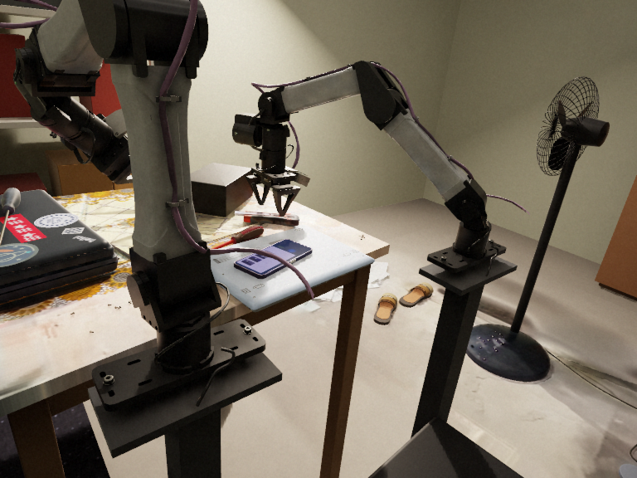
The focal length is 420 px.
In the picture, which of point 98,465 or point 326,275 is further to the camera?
point 98,465

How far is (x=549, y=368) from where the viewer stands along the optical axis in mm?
2018

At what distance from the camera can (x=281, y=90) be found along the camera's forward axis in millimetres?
907

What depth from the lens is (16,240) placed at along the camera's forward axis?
739 millimetres

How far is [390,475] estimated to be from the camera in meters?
0.865

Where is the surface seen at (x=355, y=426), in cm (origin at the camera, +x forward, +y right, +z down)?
(163.5, 14.3, 72.7)

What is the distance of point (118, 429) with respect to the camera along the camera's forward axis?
0.455m

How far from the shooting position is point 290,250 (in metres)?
0.878

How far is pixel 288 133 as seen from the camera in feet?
3.171

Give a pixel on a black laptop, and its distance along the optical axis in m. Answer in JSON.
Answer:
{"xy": [94, 270], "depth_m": 0.761}

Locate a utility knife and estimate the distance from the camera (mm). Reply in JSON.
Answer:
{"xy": [265, 217], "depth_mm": 1058}

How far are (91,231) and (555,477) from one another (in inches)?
66.60

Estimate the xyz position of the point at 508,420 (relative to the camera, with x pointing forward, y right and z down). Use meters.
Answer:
(1.731, 0.777, 0.743)

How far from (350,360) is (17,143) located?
2.051 meters

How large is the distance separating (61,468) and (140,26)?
61.9cm

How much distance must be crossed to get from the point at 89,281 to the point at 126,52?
0.510 m

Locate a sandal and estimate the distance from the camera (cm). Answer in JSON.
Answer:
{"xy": [421, 292], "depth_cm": 259.2}

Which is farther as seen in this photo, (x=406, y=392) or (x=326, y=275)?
(x=406, y=392)

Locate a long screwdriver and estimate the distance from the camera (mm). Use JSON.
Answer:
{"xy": [11, 204], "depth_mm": 829}

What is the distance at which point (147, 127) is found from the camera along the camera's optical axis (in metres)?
0.403

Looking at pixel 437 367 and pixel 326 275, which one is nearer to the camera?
pixel 326 275
